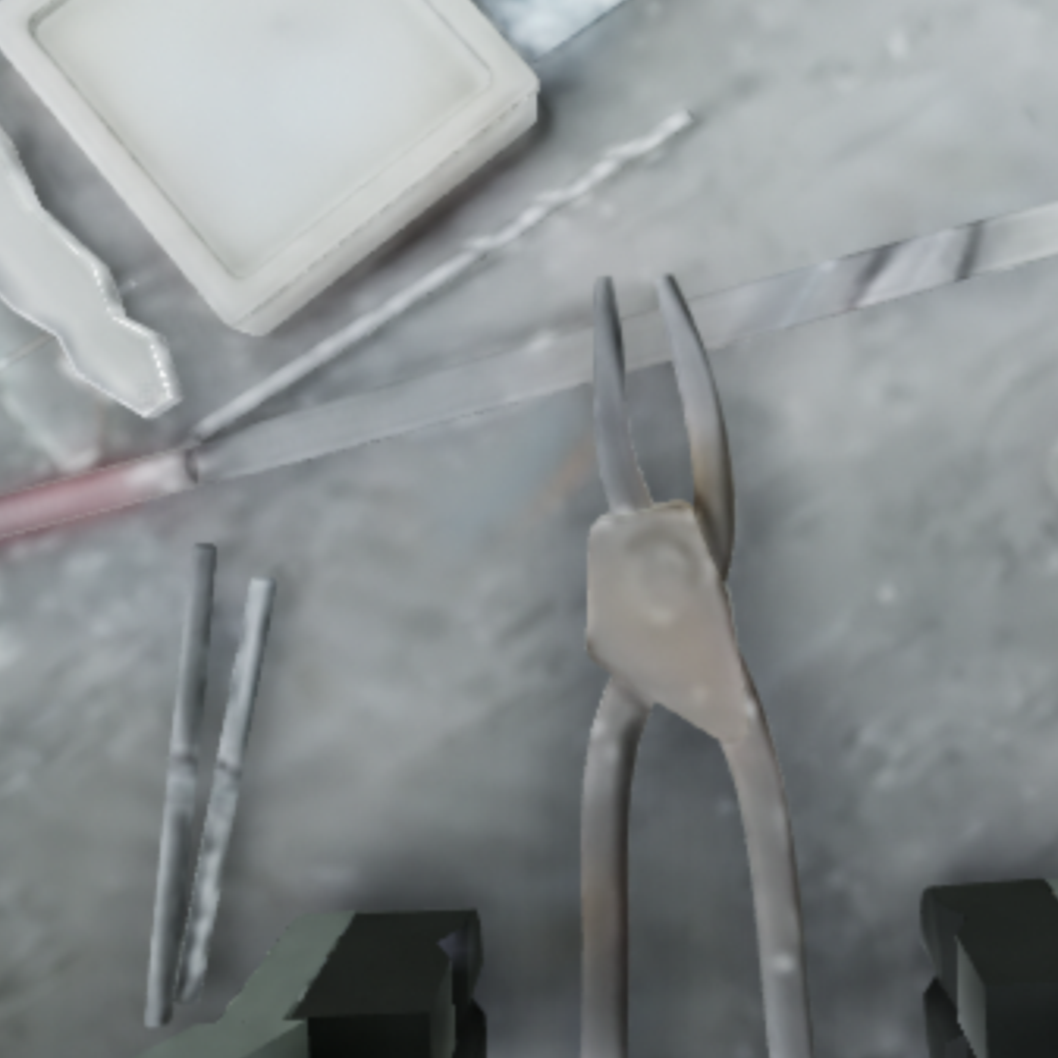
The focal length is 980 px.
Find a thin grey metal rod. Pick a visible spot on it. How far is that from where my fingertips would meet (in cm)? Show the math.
Where the fingertips would meet: pixel (703, 970), depth ≈ 8.5 cm
Thin grey metal rod: pixel (199, 930), depth ≈ 8.2 cm
Ahead = object depth − fingertip depth = 8.2 − 8.5 = -0.3 cm
Right of the fingertips ≈ -4.3 cm
Down from the fingertips ≈ -0.5 cm
Distance = √(ahead² + right² + down²) = √((-0.3)² + (-4.3)² + (-0.5)²) = 4.3 cm
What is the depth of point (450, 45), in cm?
7.6
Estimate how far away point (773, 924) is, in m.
0.079
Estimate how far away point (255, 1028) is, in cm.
6.5
